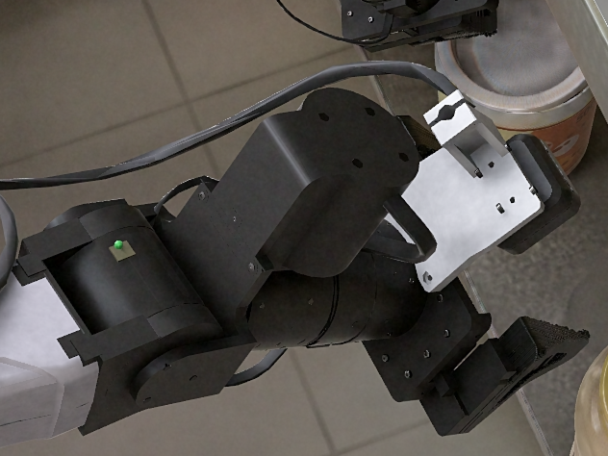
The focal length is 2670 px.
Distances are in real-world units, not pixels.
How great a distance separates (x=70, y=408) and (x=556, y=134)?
69.3cm

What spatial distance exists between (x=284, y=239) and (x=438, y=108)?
108 millimetres

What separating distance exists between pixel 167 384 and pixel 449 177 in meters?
0.171

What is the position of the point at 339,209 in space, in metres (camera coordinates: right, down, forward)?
(0.015, -0.008, 1.105)

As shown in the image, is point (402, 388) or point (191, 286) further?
point (402, 388)

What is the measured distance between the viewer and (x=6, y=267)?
3.545 ft

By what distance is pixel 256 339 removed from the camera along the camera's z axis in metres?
1.152

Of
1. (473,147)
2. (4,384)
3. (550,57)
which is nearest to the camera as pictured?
(4,384)

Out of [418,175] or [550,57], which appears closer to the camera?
[418,175]

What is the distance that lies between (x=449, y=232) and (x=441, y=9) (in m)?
0.427

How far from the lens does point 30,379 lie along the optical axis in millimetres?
1061

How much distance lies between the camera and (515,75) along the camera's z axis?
1695 mm

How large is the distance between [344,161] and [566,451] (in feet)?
2.095

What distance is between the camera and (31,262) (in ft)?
3.573

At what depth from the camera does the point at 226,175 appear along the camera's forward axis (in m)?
1.114

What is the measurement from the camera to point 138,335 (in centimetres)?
107.9

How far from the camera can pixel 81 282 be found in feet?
3.605

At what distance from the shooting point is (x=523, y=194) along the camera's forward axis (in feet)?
3.838

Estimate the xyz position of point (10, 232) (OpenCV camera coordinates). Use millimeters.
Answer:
(-121, 2, 1098)

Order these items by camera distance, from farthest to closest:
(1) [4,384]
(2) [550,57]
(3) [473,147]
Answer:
(2) [550,57]
(3) [473,147]
(1) [4,384]

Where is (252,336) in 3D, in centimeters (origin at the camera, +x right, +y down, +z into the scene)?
(-2.2, 4.5, 112.3)

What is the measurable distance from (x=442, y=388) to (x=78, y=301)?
0.657 feet

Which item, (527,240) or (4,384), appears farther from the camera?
(527,240)
